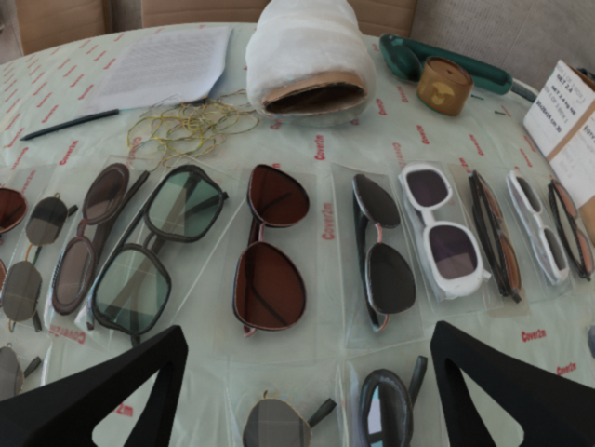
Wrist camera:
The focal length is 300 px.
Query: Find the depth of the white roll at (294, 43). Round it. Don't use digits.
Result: twenty-eight centimetres
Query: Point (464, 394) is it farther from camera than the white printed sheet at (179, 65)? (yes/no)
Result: no
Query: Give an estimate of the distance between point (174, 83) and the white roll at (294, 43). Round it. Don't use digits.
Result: nineteen centimetres
